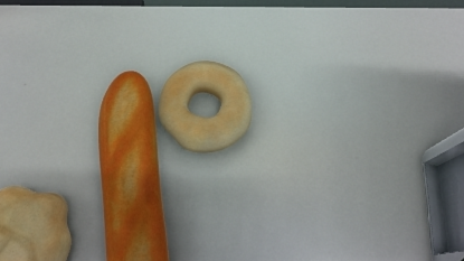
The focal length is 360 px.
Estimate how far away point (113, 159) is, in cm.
35.9
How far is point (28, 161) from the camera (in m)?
0.395
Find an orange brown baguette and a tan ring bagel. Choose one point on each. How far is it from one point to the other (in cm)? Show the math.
Orange brown baguette: at (116, 132), depth ~ 37.2 cm
Tan ring bagel: at (199, 134), depth ~ 38.2 cm
Offset in the image plane ~ 8.5 cm
Depth offset = 38.2 - 37.2 = 1.0 cm
Total distance = sqrt(offset in the image plane**2 + depth offset**2) = sqrt(8.5**2 + 1.0**2) = 8.6 cm
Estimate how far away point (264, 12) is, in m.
0.494
